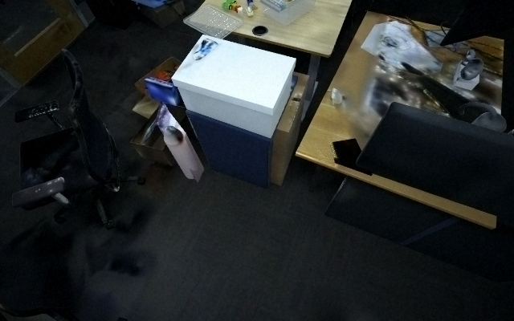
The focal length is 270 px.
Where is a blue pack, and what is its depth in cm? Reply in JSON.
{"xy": [165, 90], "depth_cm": 160.5}
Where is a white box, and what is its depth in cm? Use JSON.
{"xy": [263, 73], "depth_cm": 127.0}
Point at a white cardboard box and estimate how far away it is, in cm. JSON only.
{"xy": [204, 106], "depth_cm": 138.8}
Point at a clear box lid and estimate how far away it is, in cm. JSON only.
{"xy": [214, 22], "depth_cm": 168.9}
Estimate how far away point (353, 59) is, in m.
1.650
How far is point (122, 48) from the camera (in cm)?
287.3
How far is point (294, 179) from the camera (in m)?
2.106
